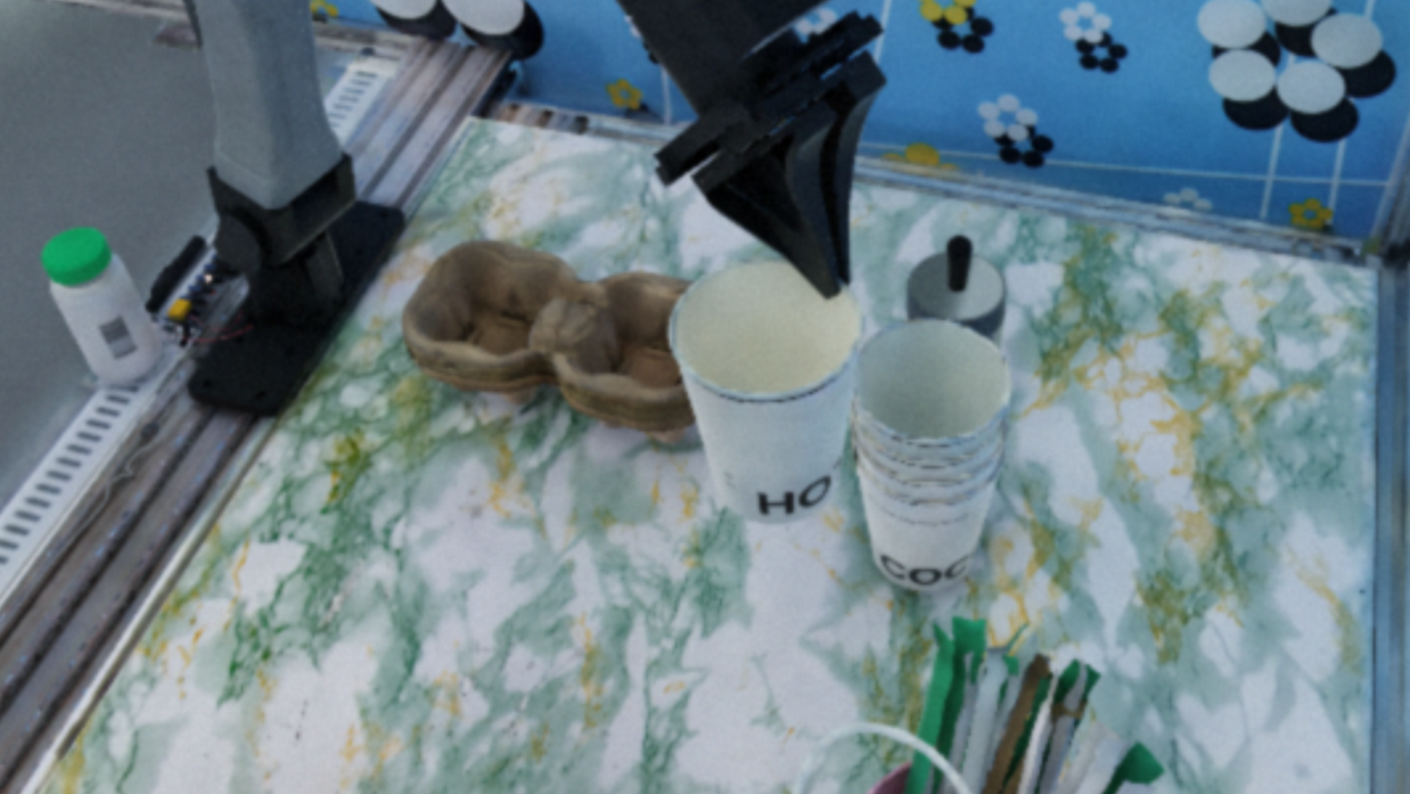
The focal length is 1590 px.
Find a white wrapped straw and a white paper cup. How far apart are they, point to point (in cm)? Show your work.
White wrapped straw: pixel (985, 721), depth ≈ 69.1 cm
White paper cup: pixel (765, 348), depth ≈ 77.7 cm
Offset in the image plane ≈ 18.1 cm
Depth offset = 77.7 - 69.1 = 8.6 cm
Straight-line distance = √(offset in the image plane² + depth offset²) = √(18.1² + 8.6²) = 20.0 cm
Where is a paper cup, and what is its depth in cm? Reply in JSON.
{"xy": [921, 408], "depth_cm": 93.5}
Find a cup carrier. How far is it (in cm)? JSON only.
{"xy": [628, 324], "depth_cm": 106.3}
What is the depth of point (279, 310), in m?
1.100
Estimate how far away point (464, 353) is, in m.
1.008
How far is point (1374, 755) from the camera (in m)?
0.889
